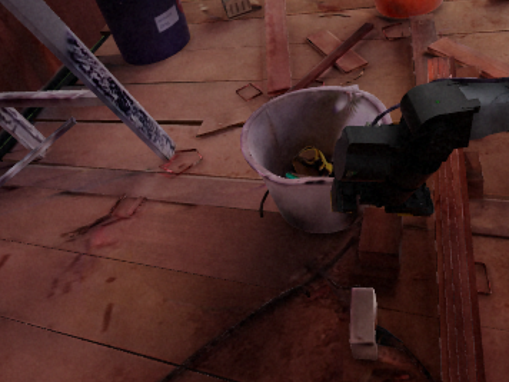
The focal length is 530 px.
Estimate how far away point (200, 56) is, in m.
1.814
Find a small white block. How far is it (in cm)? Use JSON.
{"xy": [362, 328], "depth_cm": 85.3}
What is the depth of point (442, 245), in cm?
87.4
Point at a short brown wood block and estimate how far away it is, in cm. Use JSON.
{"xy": [376, 223], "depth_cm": 100.9}
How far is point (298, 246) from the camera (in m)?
1.080
